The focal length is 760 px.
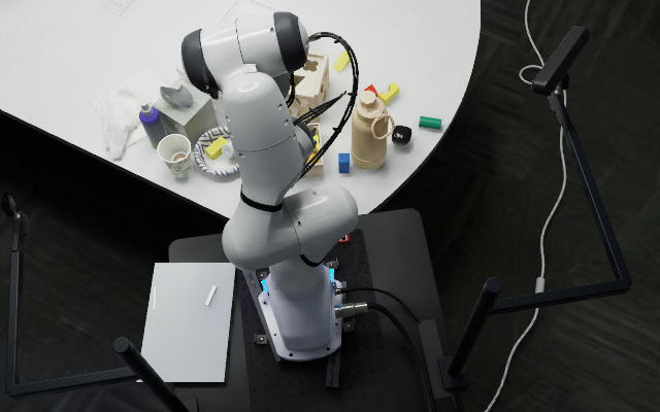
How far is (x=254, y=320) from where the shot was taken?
1692 millimetres

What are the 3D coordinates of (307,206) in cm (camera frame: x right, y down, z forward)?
(-4.0, 0.1, 135.3)

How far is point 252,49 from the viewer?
1.25 m

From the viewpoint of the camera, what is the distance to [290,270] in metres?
1.47

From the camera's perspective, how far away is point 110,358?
258.2cm

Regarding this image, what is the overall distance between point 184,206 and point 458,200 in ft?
3.37

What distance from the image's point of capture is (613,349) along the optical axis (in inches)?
100.66

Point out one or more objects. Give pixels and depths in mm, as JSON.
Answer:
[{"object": "purple spray bottle", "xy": [154, 132], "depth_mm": 2004}, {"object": "paper cup", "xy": [175, 145], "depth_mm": 2015}, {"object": "beige water bottle", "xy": [374, 151], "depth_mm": 1955}]

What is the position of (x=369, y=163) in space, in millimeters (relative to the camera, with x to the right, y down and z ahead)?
(105, -113, 1999)

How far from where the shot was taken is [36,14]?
232.1cm

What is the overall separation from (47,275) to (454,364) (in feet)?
5.69

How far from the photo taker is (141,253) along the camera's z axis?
2.76 meters

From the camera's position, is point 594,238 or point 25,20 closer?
point 25,20

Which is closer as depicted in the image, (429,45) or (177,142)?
(177,142)

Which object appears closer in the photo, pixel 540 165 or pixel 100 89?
pixel 100 89

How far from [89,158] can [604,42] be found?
84.69 inches

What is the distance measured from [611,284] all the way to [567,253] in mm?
1491

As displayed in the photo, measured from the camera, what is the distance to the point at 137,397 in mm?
2520
